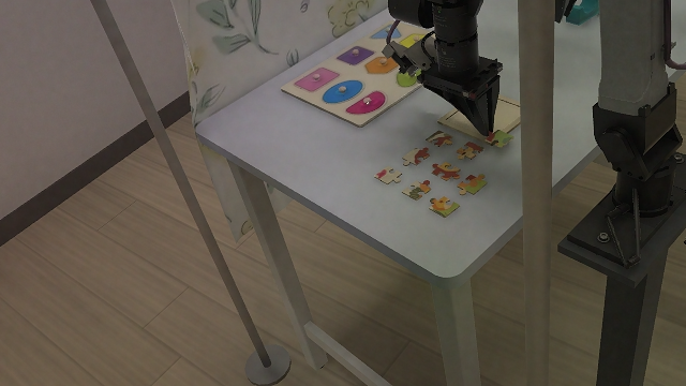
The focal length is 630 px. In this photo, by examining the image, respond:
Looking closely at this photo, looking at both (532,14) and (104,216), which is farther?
(104,216)

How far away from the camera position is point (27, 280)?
2078 mm

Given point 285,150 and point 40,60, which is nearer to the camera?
point 285,150

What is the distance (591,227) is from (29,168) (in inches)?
81.17

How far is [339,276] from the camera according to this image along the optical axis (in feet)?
5.965

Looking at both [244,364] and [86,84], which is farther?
[86,84]

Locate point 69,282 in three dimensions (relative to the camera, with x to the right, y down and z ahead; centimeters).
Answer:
(-87.5, 28.6, 202.9)

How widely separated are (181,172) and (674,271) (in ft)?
4.044

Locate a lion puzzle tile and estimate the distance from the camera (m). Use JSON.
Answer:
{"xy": [474, 189], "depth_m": 0.871}

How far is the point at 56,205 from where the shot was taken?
2364mm

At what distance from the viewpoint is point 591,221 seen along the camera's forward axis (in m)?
0.768

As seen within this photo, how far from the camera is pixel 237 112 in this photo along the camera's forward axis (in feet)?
3.808

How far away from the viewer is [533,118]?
0.433 metres

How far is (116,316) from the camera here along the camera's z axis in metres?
1.871

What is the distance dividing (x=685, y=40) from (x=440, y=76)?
46.8 cm

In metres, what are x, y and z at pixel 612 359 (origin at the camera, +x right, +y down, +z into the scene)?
(0.407, 0.252, 0.960)

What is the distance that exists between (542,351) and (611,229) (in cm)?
21.3

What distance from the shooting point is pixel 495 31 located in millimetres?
1198
